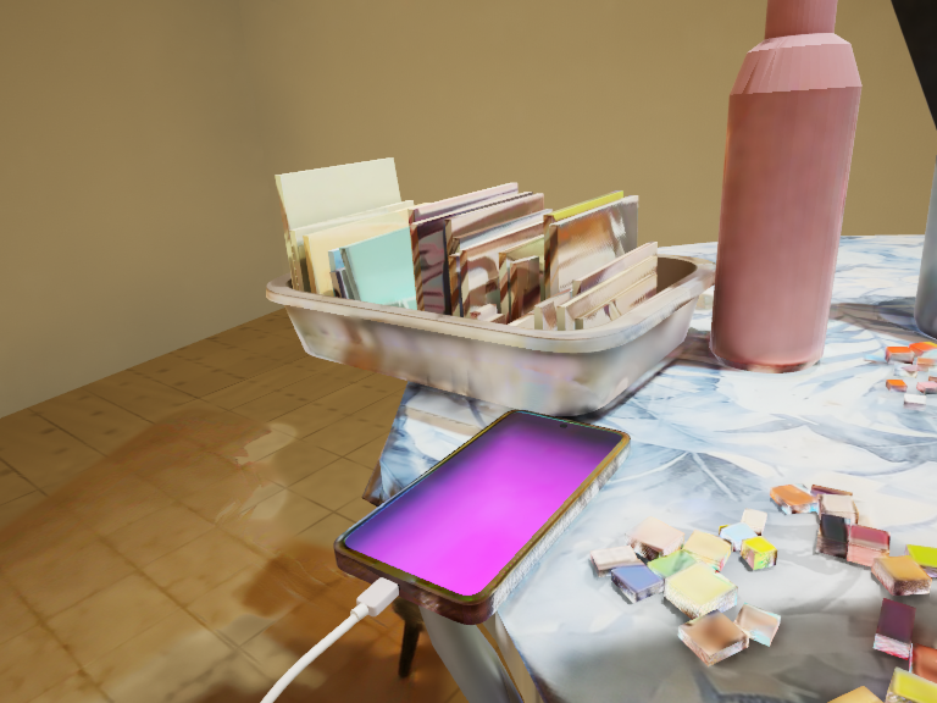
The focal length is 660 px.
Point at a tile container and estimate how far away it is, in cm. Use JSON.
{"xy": [615, 353], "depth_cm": 41.2}
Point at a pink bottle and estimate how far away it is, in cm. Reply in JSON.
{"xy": [768, 244], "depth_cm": 43.6}
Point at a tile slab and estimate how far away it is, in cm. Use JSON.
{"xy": [432, 286], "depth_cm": 46.6}
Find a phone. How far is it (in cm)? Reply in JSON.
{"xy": [486, 503], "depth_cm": 32.2}
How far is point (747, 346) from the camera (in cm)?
46.7
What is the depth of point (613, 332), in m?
0.388
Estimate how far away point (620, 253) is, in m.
0.506
